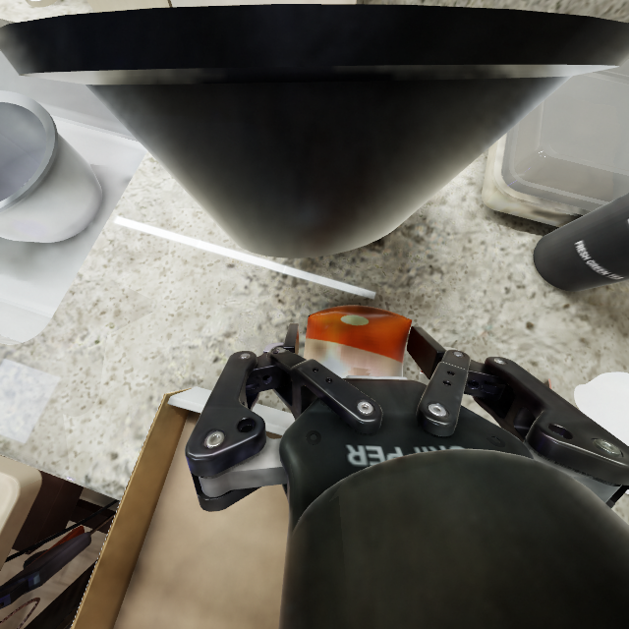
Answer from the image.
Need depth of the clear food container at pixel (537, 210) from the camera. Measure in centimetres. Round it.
Approximately 22cm

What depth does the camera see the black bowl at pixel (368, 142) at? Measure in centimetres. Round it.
Approximately 5cm

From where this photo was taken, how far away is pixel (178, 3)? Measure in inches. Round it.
Approximately 10in

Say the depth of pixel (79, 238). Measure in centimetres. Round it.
Approximately 39cm

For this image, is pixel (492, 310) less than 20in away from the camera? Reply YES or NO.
YES

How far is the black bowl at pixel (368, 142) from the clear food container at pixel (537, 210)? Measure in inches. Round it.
Approximately 11in

